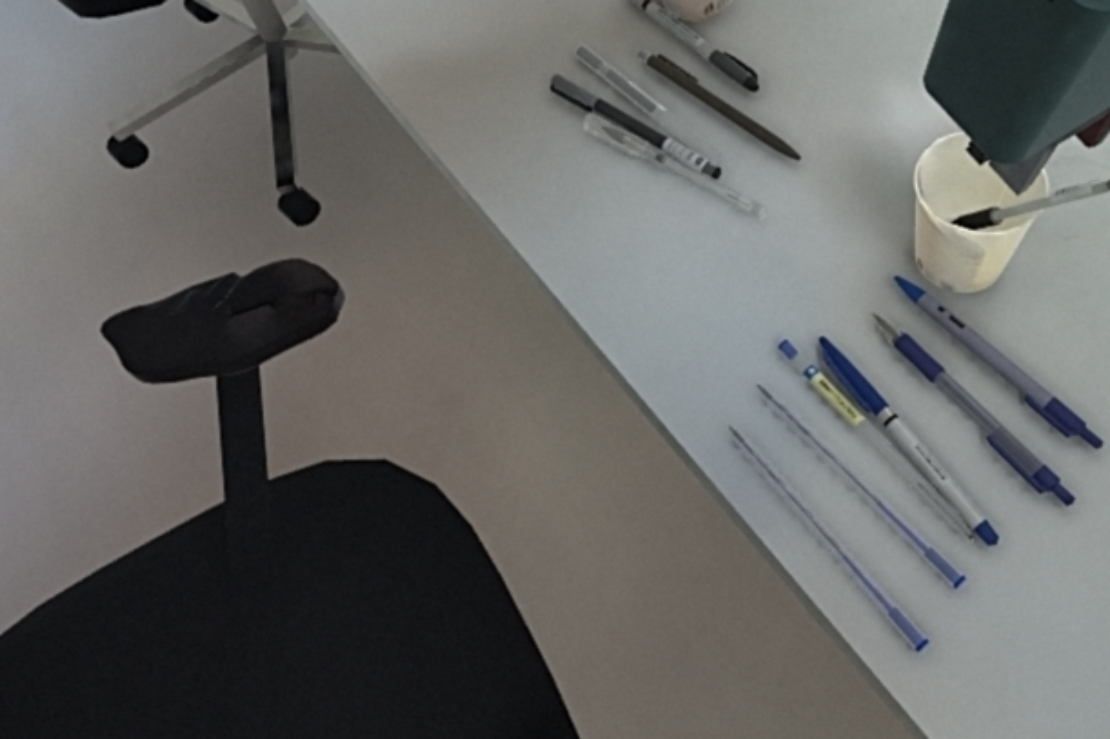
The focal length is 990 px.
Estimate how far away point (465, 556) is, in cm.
79.3
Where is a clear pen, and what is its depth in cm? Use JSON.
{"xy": [920, 489], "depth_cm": 49.5}
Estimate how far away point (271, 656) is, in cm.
74.0
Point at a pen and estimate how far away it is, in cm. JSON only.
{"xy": [1030, 474], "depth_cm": 49.6}
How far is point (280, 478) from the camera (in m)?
0.851
